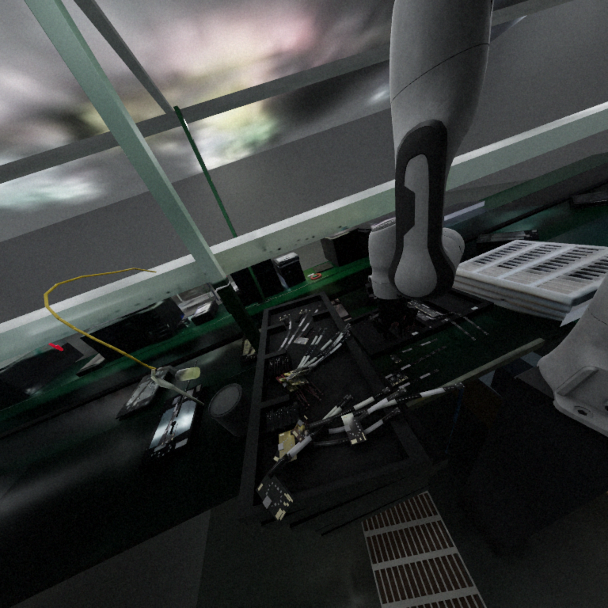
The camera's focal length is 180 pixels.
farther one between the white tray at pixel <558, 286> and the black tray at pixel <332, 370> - The white tray
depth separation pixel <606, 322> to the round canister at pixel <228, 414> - 0.25m
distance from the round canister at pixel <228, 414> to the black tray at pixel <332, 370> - 0.33m
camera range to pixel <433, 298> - 0.31m
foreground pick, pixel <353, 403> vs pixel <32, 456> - Pixel <353, 403>
